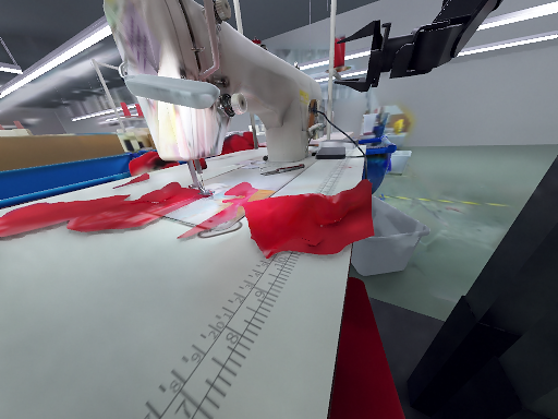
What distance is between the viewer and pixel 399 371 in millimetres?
462

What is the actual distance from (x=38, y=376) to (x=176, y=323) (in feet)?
0.17

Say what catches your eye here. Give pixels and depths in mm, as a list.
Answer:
- tension knob [235,104]: 194 mm
- thin black slab [335,154]: 446 mm
- white sewing machine [159,38]: 148 mm

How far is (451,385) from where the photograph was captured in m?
0.32

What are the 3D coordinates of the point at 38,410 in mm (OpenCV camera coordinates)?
(-91, 76, 62)

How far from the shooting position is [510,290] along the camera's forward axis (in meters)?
0.21

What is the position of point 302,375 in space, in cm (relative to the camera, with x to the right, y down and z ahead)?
(0.9, 6.6, 6.6)

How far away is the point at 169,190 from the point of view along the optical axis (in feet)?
0.94

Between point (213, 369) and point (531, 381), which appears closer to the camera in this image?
point (213, 369)

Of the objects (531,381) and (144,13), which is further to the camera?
(531,381)

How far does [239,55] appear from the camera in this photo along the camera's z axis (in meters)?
0.22

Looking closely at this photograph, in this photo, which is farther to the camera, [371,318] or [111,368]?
[371,318]

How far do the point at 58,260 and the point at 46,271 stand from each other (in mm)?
14

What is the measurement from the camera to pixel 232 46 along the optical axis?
8.19 inches

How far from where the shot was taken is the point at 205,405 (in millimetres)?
60

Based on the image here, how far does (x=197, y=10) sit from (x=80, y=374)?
294 millimetres

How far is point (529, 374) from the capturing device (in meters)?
0.18

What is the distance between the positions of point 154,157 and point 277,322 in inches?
24.01
